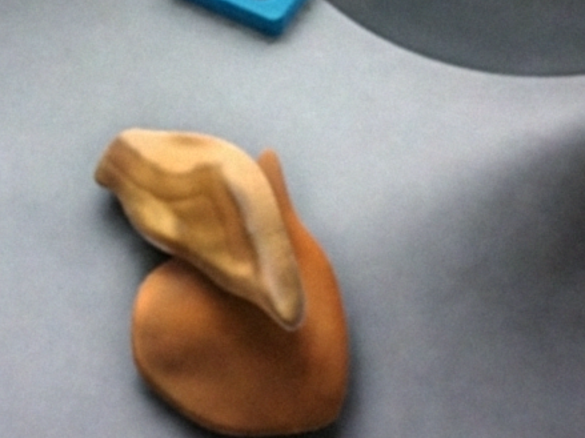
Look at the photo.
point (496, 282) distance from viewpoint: 8.5 inches
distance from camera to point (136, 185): 7.9 inches
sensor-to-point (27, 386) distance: 7.7 inches
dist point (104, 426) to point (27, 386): 0.8 inches
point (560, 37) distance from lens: 8.3 inches
